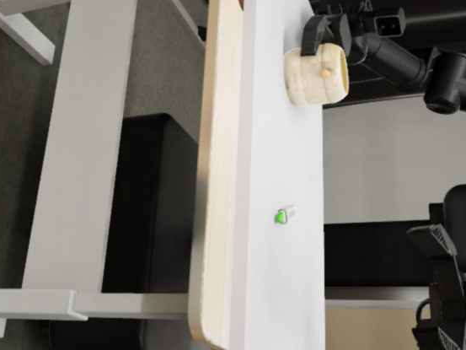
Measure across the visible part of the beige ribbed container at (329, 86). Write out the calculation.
Real span ≈ 8.9 cm
Opposite edges: (313, 55), (319, 104)
Span in the image = √((319 - 313)² + (104 - 55)²) = 49 px
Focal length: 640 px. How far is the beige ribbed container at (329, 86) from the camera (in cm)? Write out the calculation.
Distance = focal length · real span / span in the image = 640 · 8.9 / 49 = 116.2 cm
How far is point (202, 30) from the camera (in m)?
2.58
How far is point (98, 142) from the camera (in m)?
1.15
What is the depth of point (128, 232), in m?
1.40
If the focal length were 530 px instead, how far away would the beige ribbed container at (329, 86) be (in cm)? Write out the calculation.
Distance = focal length · real span / span in the image = 530 · 8.9 / 49 = 96.3 cm
